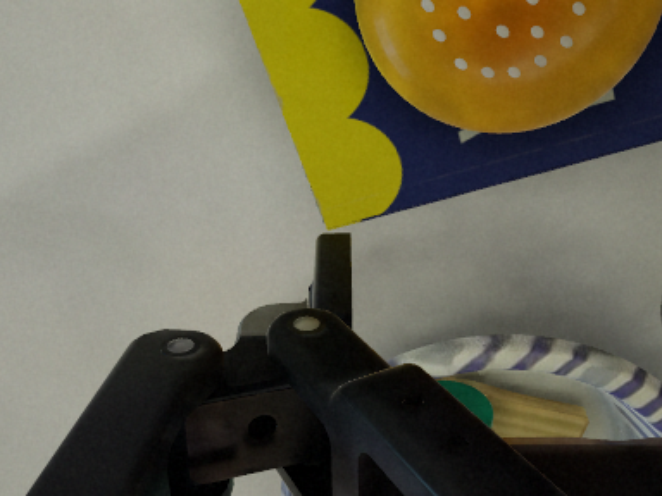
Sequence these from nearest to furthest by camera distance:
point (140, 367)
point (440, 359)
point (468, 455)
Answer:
point (468, 455) < point (140, 367) < point (440, 359)

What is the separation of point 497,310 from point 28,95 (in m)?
0.174

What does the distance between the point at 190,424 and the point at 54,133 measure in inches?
7.00

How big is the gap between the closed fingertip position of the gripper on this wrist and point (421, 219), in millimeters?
102

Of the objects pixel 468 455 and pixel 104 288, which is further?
pixel 104 288

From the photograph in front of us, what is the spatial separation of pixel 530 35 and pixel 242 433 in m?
0.110

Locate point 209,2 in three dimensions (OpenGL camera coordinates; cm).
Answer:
(-3.6, 7.3, -24.3)

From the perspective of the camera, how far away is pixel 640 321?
289 millimetres

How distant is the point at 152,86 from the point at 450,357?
0.126m

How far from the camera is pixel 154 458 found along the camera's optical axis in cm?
9.7

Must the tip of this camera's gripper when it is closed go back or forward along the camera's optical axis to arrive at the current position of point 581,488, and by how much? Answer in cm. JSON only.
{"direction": "back", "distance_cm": 8.2}

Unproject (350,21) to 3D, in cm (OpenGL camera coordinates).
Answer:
(0.5, 5.6, -20.1)

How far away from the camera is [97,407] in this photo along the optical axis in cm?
10.3

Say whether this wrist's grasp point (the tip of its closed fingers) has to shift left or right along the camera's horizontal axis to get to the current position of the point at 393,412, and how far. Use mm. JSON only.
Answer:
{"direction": "left", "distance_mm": 29}

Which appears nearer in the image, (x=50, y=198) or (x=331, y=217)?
(x=331, y=217)

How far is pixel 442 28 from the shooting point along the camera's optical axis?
7.07 inches

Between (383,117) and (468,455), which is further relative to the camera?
(383,117)

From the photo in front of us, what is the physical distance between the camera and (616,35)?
0.591 feet

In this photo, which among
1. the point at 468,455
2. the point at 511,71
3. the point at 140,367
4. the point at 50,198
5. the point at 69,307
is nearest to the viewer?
the point at 468,455

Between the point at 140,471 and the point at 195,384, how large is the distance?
0.019 m

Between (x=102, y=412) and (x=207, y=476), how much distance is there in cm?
2.4

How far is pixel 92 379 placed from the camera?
12.45 inches

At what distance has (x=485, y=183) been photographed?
0.221 metres

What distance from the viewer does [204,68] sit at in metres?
0.253

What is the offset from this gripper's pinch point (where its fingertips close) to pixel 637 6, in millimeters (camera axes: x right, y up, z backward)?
(30, 56, -5)

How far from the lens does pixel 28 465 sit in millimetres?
341

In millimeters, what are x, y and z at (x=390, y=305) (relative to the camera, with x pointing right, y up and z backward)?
(21, -21, -292)
